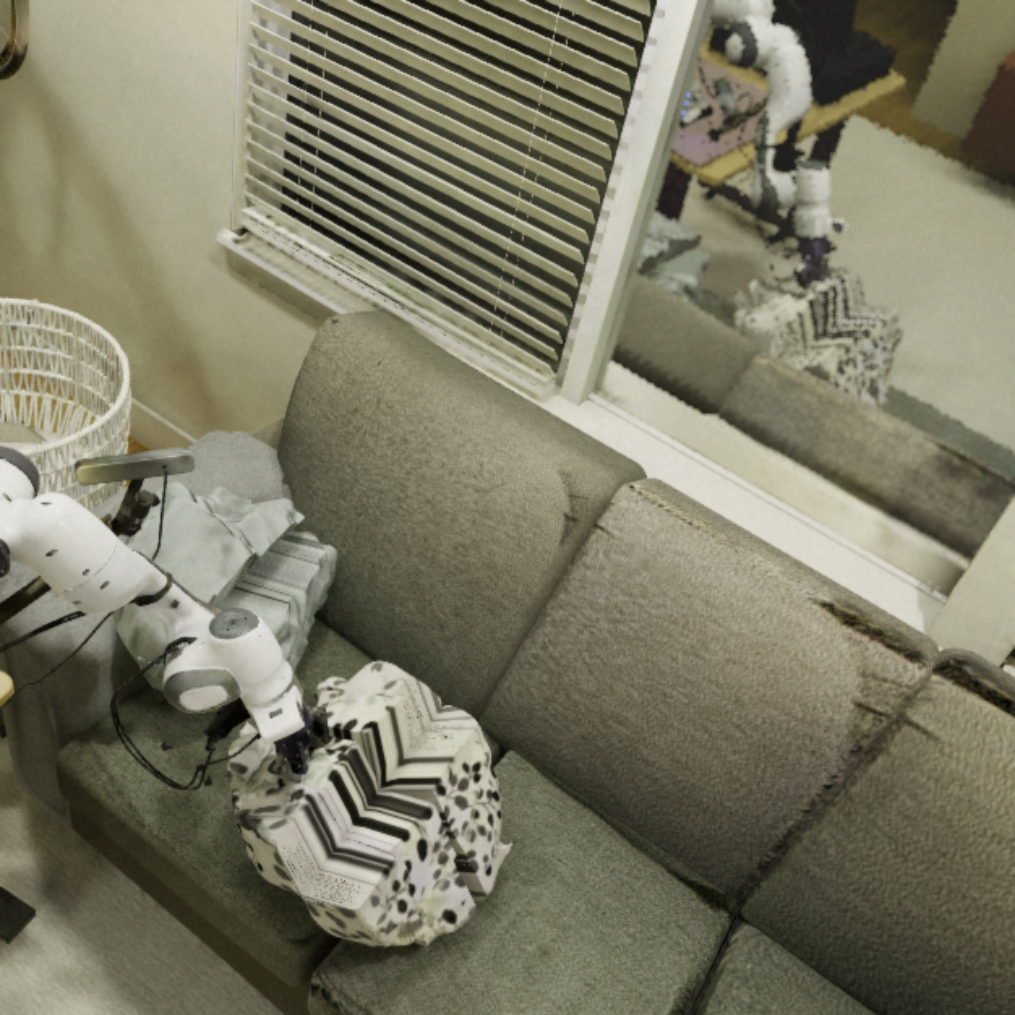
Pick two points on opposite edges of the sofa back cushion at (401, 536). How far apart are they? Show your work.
True size ≈ 60.6 cm
Edge pixels: (343, 635), (495, 381)
Size in the image = √((495 − 343)² + (635 − 381)²) = 296 px
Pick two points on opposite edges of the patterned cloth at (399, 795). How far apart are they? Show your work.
True size ≈ 42.6 cm
Edge pixels: (288, 890), (480, 728)
Size in the image = √((480 − 288)² + (890 − 728)²) = 251 px
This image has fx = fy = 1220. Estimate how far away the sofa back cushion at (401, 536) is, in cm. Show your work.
Depth = focal length × true size / size in the image = 1220 × 60.6 / 296 = 249.8 cm
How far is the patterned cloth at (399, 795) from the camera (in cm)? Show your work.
Depth = focal length × true size / size in the image = 1220 × 42.6 / 251 = 207.1 cm
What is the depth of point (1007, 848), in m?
2.003
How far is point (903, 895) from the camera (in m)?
2.077
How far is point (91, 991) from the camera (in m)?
2.350
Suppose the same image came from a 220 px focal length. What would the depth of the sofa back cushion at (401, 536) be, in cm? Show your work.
Depth = focal length × true size / size in the image = 220 × 60.6 / 296 = 45.0 cm
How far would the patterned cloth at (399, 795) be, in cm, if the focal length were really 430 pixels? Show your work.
Depth = focal length × true size / size in the image = 430 × 42.6 / 251 = 73.0 cm
